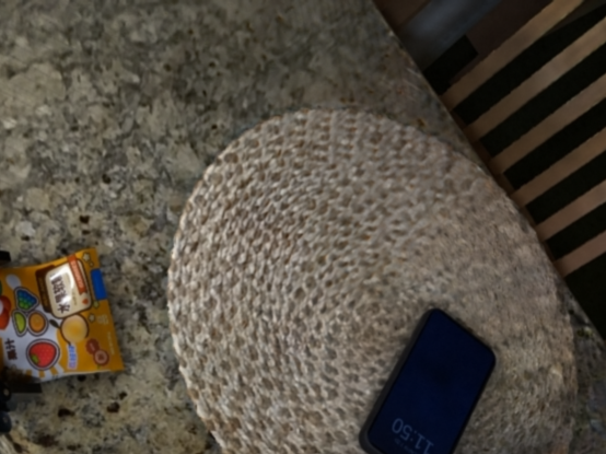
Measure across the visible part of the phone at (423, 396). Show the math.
True size ≈ 7.6 cm
Opposite edges: (388, 378), (469, 421)
Size in pixels = sqrt((469 - 388)^2 + (421 - 378)^2) = 92 px
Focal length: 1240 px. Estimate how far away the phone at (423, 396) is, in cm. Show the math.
Depth = focal length * true size / size in pixels = 1240 * 7.6 / 92 = 102.4 cm
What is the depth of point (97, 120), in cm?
93.5
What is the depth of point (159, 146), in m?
0.953
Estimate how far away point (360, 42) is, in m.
1.084
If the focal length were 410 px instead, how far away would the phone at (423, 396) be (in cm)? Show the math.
Depth = focal length * true size / size in pixels = 410 * 7.6 / 92 = 33.9 cm
